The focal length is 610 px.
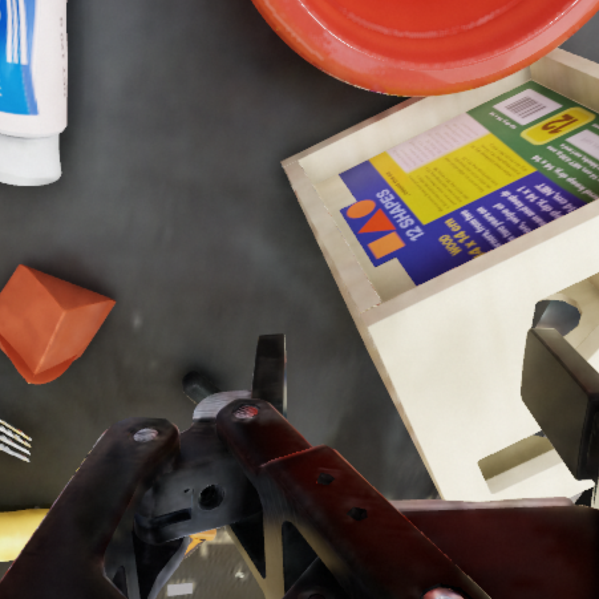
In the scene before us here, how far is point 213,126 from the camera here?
28.6 cm

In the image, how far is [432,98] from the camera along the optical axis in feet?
0.97

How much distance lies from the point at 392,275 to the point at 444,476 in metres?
0.08

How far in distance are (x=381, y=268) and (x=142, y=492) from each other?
151mm

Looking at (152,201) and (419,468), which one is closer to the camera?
(152,201)

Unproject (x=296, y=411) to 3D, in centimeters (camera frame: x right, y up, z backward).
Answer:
(-0.2, -7.3, -40.3)

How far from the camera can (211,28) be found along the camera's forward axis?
0.860ft

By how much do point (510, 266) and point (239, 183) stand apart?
156 mm

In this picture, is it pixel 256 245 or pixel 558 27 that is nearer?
pixel 558 27

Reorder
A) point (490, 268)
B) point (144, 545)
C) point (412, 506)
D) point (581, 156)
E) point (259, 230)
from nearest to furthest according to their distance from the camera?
point (412, 506) < point (144, 545) < point (490, 268) < point (581, 156) < point (259, 230)

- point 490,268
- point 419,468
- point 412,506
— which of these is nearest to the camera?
point 412,506

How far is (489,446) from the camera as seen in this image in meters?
0.24

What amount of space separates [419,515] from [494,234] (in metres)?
0.15

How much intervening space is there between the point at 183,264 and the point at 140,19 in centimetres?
12.1

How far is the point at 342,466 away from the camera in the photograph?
0.316 ft

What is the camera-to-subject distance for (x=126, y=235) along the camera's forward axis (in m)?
0.31

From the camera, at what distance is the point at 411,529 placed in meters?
0.08

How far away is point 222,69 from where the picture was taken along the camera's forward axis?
27.3 centimetres

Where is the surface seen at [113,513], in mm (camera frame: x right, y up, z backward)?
(-28, -32, -93)

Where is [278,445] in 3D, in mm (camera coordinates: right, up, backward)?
(-4, -26, -109)

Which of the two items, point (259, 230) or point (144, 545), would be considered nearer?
point (144, 545)

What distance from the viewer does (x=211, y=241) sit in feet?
1.05

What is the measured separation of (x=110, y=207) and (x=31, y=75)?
3.20 inches
